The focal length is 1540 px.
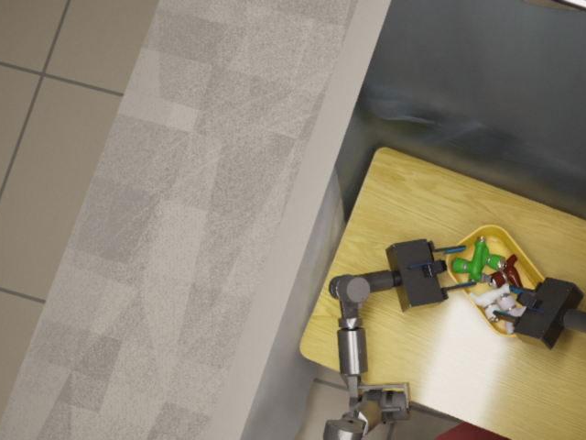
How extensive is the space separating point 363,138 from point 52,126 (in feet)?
4.343

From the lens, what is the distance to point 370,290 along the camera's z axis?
326.3 cm

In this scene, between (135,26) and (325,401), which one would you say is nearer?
(325,401)

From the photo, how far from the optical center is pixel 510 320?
330.5cm

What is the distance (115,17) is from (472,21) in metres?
2.112

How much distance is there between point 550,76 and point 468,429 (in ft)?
4.450

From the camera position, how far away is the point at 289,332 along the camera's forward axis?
3292 millimetres

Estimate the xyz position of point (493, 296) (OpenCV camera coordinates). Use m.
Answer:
(0.442, 0.168, 3.386)

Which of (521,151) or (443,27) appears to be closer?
(443,27)

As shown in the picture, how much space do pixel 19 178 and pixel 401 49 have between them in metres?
1.898

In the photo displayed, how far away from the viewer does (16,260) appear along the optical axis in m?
4.353

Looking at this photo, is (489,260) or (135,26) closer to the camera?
(489,260)

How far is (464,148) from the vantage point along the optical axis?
3229 millimetres

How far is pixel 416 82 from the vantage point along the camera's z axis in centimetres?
298.1

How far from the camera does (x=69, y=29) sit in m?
4.508

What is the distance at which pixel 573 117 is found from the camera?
281.9cm

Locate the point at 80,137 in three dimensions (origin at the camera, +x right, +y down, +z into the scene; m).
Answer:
(-0.609, -0.237, 4.421)
